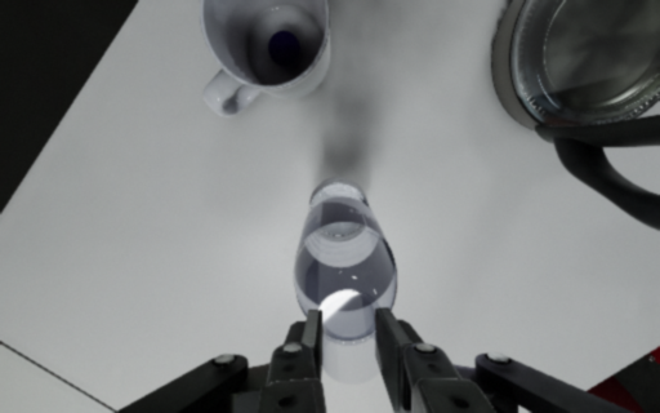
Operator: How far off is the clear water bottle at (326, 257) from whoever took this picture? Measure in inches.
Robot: It's about 5.6 inches away.
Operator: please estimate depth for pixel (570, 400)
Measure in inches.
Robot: That's 2.4 inches.
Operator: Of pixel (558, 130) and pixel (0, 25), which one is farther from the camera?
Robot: Pixel (0, 25) is further away.
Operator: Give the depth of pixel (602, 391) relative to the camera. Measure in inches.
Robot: Roughly 17.8 inches.
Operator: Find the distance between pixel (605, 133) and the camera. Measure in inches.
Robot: It's about 8.2 inches away.
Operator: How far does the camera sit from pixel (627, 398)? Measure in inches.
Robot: Somewhere near 17.2 inches.
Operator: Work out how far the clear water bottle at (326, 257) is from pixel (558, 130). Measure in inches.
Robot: Approximately 9.7 inches.
